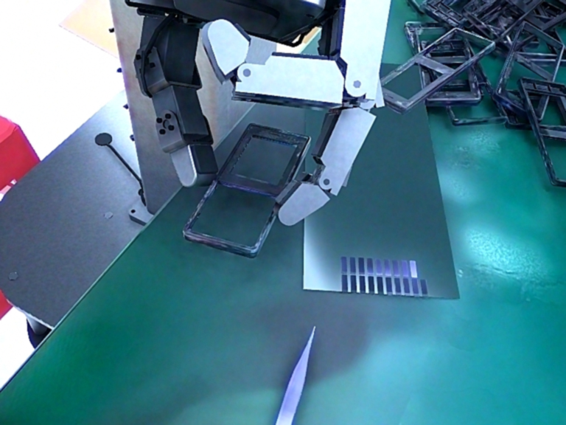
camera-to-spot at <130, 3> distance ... 34.5 cm
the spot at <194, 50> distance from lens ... 43.6 cm
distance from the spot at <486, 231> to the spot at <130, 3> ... 32.0 cm
